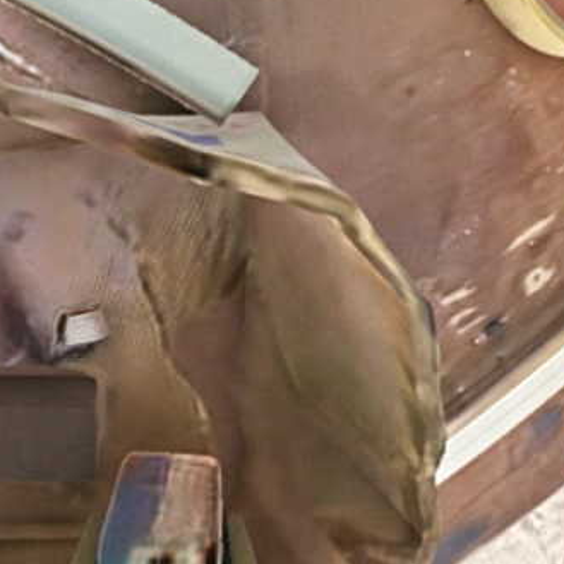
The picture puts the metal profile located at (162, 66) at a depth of 15cm.
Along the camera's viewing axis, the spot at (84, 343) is 21cm out.
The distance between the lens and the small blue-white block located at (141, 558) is 13cm.
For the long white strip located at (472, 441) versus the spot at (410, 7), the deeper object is the long white strip located at (472, 441).
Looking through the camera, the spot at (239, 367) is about 23cm away.
